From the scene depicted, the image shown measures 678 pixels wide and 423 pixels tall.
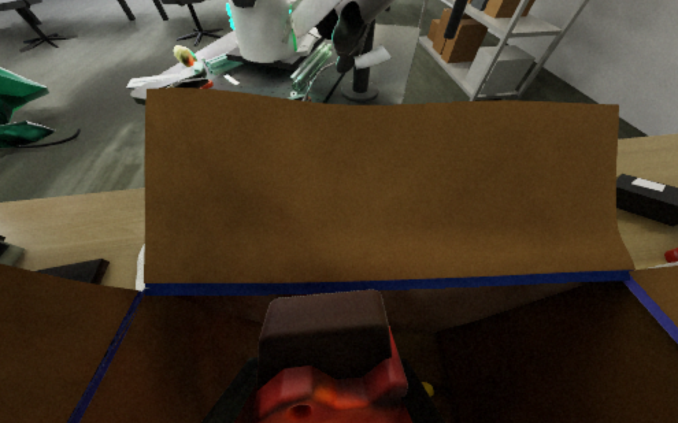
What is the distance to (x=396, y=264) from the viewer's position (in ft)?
0.330

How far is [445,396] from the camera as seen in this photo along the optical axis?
253mm

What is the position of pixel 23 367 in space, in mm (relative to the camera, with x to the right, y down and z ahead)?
(-96, 47, 63)

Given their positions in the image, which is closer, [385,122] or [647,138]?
[385,122]

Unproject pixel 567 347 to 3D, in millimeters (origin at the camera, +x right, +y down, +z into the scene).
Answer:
(144, 85, 136)

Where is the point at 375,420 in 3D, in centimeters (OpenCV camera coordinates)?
(1.0, 5.4, 5.6)

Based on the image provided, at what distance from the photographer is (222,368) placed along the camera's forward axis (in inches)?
6.69

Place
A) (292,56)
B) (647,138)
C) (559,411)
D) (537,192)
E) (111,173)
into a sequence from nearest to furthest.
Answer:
(537,192) → (559,411) → (292,56) → (647,138) → (111,173)

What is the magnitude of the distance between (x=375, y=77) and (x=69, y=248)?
692mm

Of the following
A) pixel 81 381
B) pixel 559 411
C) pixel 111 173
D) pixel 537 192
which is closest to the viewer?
pixel 81 381

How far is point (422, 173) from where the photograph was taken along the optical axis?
0.102 meters

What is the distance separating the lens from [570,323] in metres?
0.134

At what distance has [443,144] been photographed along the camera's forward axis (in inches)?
3.94

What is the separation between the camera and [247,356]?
0.224 metres

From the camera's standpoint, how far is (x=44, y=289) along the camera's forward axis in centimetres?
6.7

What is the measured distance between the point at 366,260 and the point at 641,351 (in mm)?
140

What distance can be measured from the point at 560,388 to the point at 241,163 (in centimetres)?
23.8

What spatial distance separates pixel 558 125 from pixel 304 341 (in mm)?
144

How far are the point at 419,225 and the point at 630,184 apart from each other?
568mm

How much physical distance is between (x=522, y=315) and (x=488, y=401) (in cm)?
10.1

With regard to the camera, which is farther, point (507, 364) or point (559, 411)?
point (507, 364)

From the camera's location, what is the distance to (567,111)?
0.337 ft

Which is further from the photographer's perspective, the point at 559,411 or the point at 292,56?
the point at 292,56
